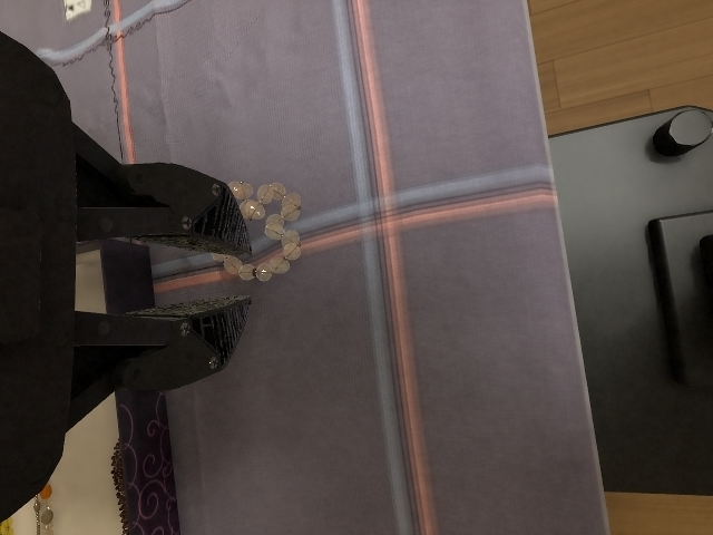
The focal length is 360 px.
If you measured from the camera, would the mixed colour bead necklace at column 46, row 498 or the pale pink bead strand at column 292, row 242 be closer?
The pale pink bead strand
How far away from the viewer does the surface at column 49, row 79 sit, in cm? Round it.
7 centimetres
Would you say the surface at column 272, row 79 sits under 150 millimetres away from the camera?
No
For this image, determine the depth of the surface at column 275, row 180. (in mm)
216 millimetres
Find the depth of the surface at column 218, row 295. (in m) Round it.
0.23 metres
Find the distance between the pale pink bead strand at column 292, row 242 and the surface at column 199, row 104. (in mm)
116 millimetres
